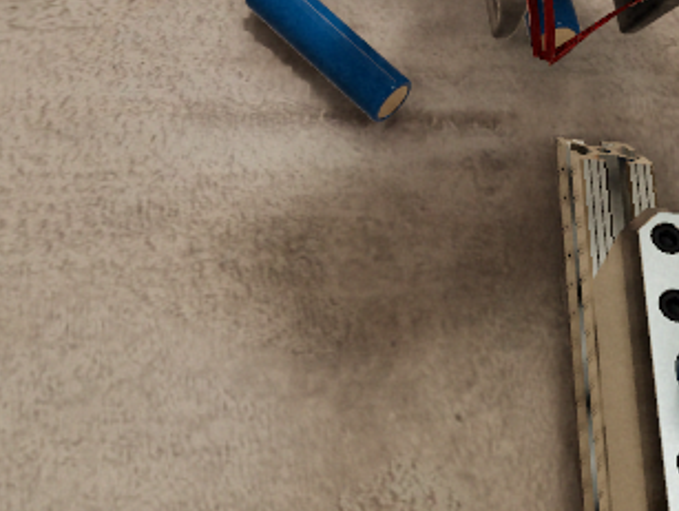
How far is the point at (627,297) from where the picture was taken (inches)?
16.1 inches
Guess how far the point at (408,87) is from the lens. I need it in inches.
19.5 inches
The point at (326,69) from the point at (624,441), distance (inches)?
6.6 inches
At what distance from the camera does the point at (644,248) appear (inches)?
16.3 inches
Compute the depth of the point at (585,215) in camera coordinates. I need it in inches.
18.2 inches
